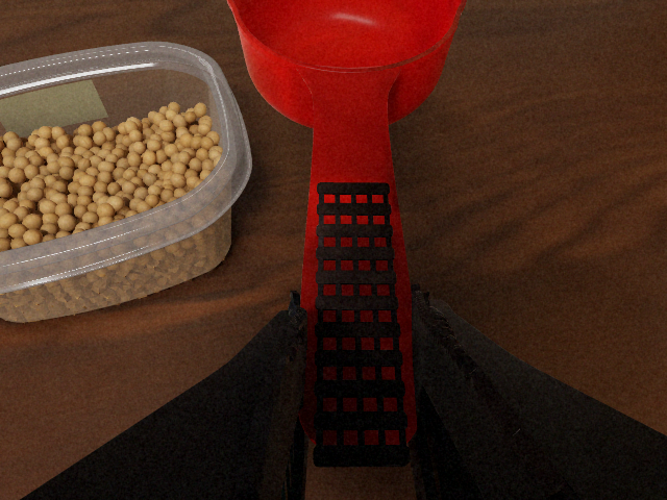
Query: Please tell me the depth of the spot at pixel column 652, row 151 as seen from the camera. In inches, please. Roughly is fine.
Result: about 12 in
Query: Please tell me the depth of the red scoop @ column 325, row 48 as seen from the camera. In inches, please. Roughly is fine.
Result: about 7 in
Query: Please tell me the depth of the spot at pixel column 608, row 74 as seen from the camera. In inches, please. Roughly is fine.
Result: about 13 in
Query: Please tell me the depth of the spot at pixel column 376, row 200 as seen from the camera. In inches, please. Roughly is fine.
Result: about 4 in
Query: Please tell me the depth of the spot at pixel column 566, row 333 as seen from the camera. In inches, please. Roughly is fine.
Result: about 9 in
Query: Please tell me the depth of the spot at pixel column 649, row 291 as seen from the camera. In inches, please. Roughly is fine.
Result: about 10 in
